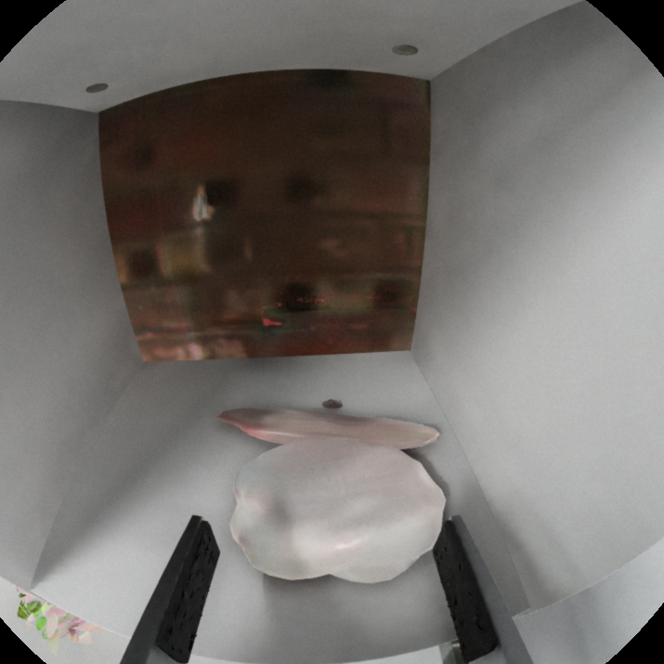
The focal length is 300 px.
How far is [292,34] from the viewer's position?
0.095 metres

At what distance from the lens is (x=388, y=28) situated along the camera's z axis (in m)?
0.086

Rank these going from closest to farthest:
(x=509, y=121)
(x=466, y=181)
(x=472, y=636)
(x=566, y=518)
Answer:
(x=472, y=636)
(x=566, y=518)
(x=509, y=121)
(x=466, y=181)

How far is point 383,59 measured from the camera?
0.126 m

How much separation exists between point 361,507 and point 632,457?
0.367 ft

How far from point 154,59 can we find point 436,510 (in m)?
0.275

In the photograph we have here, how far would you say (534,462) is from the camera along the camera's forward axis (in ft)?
0.316

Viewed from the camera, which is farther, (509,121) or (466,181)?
(466,181)

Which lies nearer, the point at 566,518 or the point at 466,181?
the point at 566,518

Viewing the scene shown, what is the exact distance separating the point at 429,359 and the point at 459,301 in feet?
0.211

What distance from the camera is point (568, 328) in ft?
0.271

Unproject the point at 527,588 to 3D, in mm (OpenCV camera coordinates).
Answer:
(91, 116, 76)

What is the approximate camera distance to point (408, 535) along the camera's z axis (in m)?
0.106

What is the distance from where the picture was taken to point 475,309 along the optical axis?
0.150 m

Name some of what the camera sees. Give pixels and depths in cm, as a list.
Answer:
- white lumpy disc (347, 475): 13.5 cm

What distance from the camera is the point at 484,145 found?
0.117 metres

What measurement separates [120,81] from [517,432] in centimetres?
29.1

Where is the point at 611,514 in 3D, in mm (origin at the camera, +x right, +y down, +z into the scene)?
(91, 57, 50)
